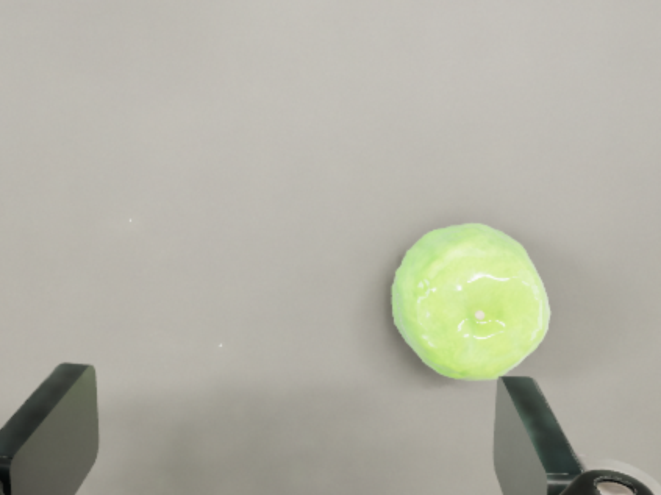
Which is nearer to us in this shot, the spot at (58,297) or the green apple at (455,294)?
Answer:
The green apple at (455,294).
Tell me how far into the scene the spot at (77,149) sits, measured from the camera.
Answer:
38.0 cm.
How far away from the viewer does the spot at (589,225) sit?
Answer:
37.9 cm.
Would you say the spot at (388,400) lies more than 50 cm from where the camera is? (Y/N)
Answer:
N.
does the camera sit more than 78 cm from the spot at (119,249)
(Y/N)
Answer:
N.
Check whether the distance from the camera to the spot at (269,119) exceeds 16 cm. (Y/N)
Answer:
Y.
What distance separates the spot at (325,416) from the camera?
Answer:
39.3 cm.
